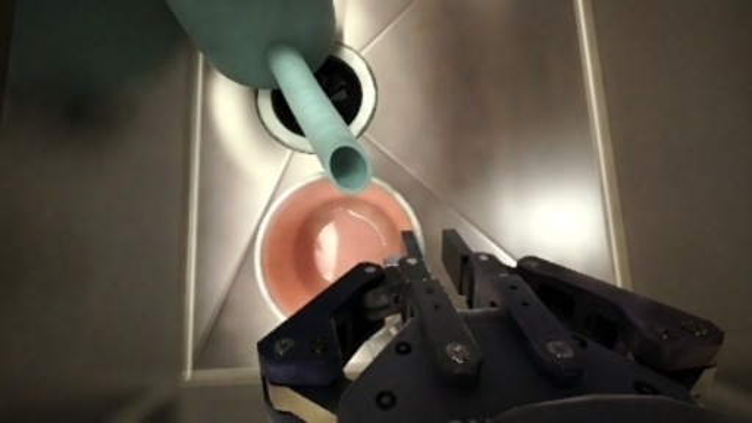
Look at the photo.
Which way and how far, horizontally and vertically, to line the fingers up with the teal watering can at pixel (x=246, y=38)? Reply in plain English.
That's 123 millimeters left and 126 millimeters up.
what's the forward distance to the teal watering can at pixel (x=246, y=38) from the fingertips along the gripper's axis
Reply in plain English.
83 millimeters or so.
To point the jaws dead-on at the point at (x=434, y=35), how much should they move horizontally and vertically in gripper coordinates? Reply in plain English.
The in-plane displacement from the gripper axis to the point at (x=434, y=35) amounts to 31 millimeters right and 150 millimeters up.
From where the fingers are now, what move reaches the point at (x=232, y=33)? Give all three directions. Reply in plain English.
130 millimeters left, 129 millimeters up and 79 millimeters forward in the hand's frame.
